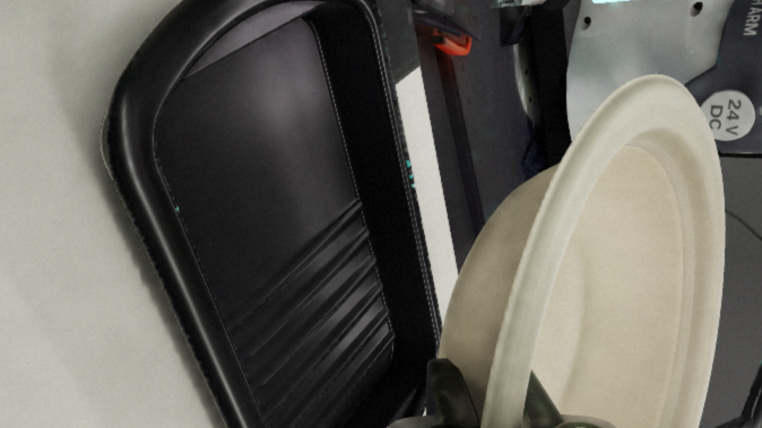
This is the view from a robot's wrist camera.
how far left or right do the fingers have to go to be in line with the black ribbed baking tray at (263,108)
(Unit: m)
0.068 m to the left.
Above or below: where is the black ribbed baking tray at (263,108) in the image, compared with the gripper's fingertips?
Above.
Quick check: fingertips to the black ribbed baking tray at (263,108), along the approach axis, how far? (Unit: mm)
136 mm.
